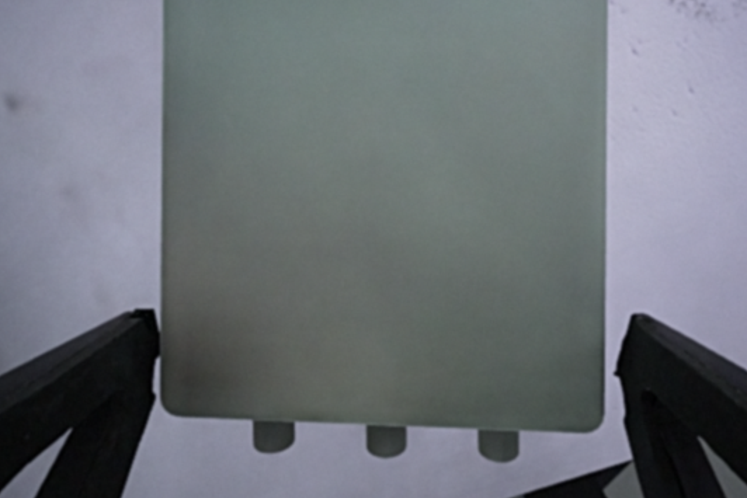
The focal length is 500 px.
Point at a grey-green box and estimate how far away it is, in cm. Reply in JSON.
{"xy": [351, 197], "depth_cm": 8.8}
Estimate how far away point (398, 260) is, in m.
0.09
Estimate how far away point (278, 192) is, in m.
0.09
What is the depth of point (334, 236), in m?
0.09
